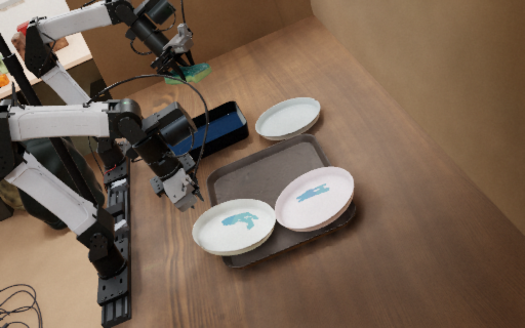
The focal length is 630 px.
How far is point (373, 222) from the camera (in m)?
1.267
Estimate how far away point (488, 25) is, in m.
0.910
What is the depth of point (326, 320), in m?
1.105
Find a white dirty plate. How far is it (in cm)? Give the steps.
Location: (251, 217)
Opposite edges: (194, 227), (273, 227)
Apparent size = 273 - 194 = 79 px
Physical size ~ 17.7 cm
Distance from the camera = focal length * physical size / apparent size = 630 * 17.7 / 79 = 141.2 cm
